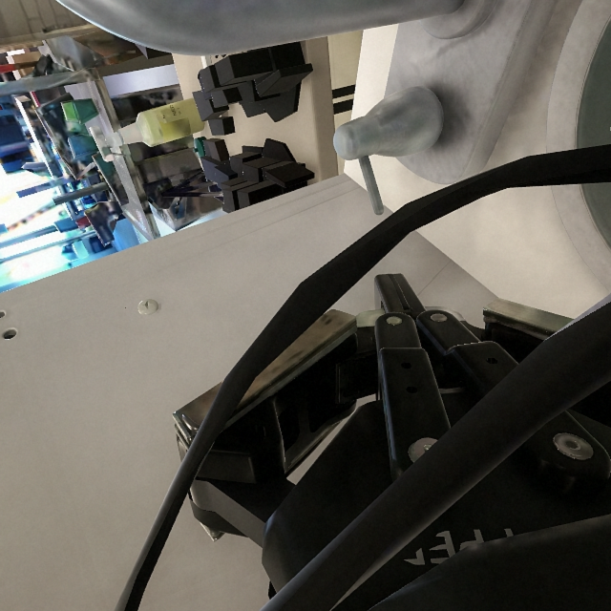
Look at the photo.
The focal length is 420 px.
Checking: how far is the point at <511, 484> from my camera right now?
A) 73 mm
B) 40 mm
A
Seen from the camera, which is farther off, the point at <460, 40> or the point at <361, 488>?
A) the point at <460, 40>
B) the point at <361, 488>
A
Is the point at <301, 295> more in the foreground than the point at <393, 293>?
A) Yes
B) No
A
